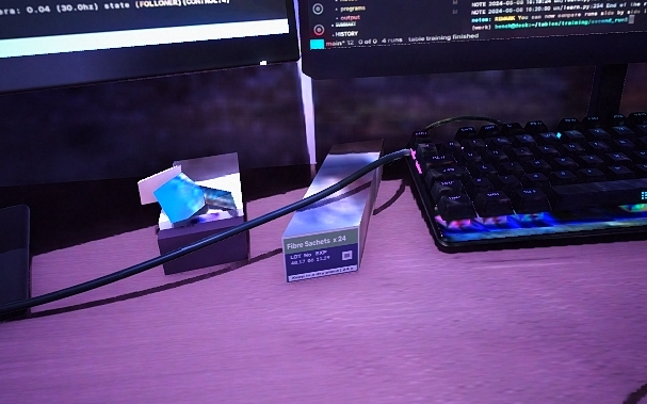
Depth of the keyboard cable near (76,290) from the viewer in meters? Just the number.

0.275

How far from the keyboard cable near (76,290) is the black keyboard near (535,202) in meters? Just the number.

0.280

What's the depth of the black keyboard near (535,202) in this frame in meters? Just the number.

0.315

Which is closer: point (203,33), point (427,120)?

point (203,33)

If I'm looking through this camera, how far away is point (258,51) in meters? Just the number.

0.318

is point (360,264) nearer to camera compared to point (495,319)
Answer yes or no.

no

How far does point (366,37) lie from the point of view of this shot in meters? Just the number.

0.339

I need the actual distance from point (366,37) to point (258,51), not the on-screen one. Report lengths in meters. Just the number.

0.076

